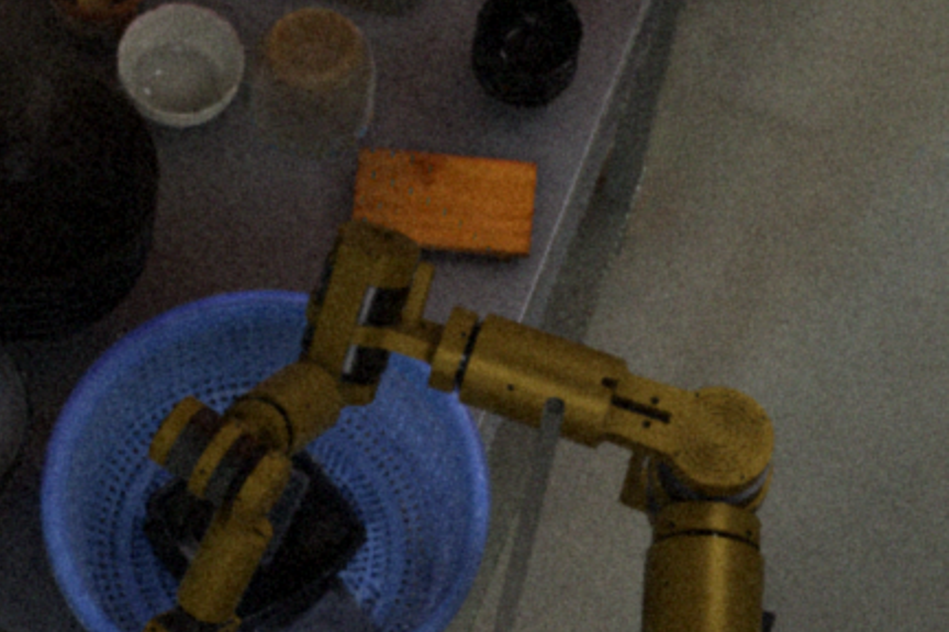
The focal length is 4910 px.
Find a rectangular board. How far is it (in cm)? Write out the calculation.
Position in the image: (484, 220)
Endpoints: (353, 196), (533, 214)
Apparent size = √((533 − 353)² + (214 − 196)²) = 181 px
Physical size ≈ 16.9 cm
Distance = focal length × physical size / apparent size = 4910 × 16.9 / 181 = 458.4 cm
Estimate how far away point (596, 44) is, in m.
4.694
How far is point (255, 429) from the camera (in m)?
4.034
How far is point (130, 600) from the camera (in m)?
4.419
